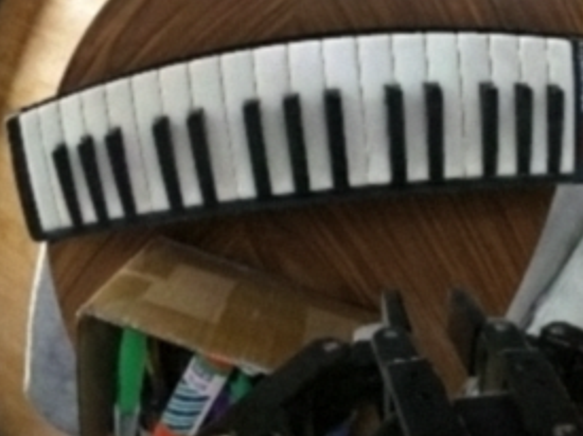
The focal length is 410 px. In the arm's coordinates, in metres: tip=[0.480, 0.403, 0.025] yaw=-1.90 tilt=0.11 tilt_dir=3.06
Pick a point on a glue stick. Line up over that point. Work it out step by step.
Glue stick: at (174, 424)
Spot straight below the gripper: (387, 224)
Gap right in the image: about -0.151 m
Gap up in the image: about -0.099 m
Image right, in the arm's axes = (cos(yaw), sin(yaw)) = (cos(-1.90), sin(-1.90)) = (-0.323, -0.946)
Image up, in the arm's axes = (-sin(yaw), cos(yaw)) = (0.946, -0.323)
Move = gap right * image right + gap up * image up = -0.151 * (-0.323, -0.946) + (-0.099) * (0.946, -0.323) = (-0.045, 0.175) m
New position = tip + move = (0.480, 0.403) + (-0.045, 0.175) = (0.435, 0.578) m
Distance to move = sqrt((-0.045)^2 + 0.175^2) = 0.181 m
Lined up before moving (within 0.02 m)? 0.181 >= 0.02, so no
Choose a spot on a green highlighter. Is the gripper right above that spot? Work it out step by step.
Green highlighter: at (124, 413)
Spot straight below the gripper: (387, 224)
Gap right in the image: about -0.194 m
Gap up in the image: about -0.097 m
Image right, in the arm's axes = (cos(yaw), sin(yaw)) = (cos(-1.90), sin(-1.90)) = (-0.323, -0.946)
Image up, in the arm's axes = (-sin(yaw), cos(yaw)) = (0.946, -0.323)
Move = gap right * image right + gap up * image up = -0.194 * (-0.323, -0.946) + (-0.097) * (0.946, -0.323) = (-0.029, 0.215) m
New position = tip + move = (0.480, 0.403) + (-0.029, 0.215) = (0.451, 0.618) m
Distance to move = sqrt((-0.029)^2 + 0.215^2) = 0.217 m
Lined up (within 0.02 m)? 0.217 >= 0.02, so no
